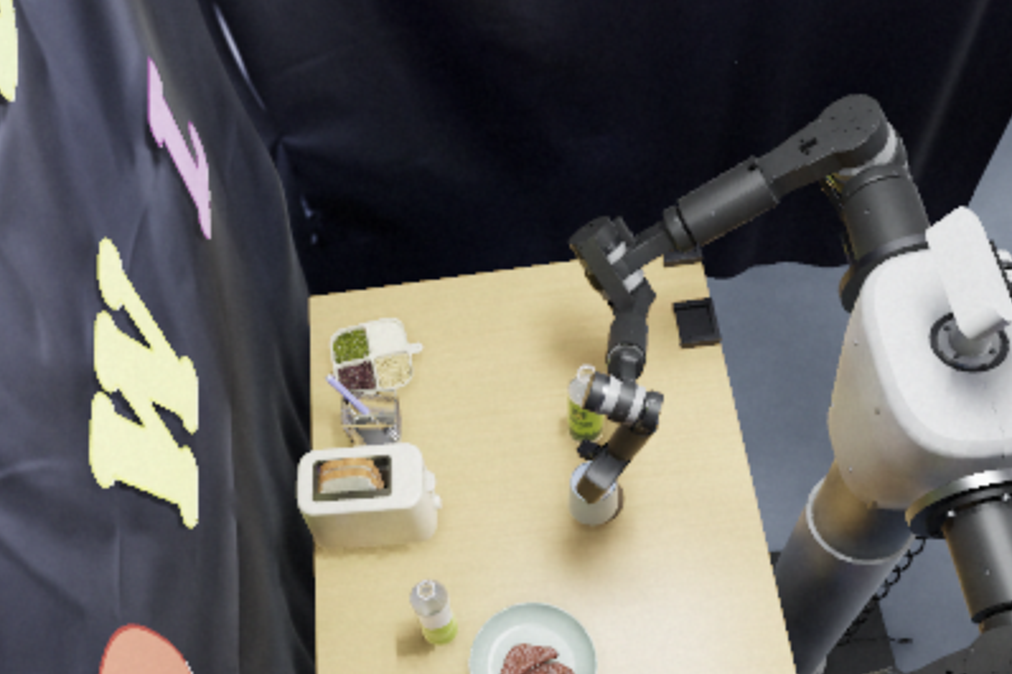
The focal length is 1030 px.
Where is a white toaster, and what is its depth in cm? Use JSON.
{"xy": [410, 487], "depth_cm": 177.4}
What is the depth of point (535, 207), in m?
2.699
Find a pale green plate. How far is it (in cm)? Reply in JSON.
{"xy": [575, 637], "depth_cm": 178.1}
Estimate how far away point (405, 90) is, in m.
2.350
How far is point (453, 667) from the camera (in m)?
1.801
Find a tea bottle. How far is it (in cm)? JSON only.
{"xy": [433, 609], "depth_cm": 166.1}
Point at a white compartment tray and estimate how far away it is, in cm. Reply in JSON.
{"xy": [387, 367], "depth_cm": 206.4}
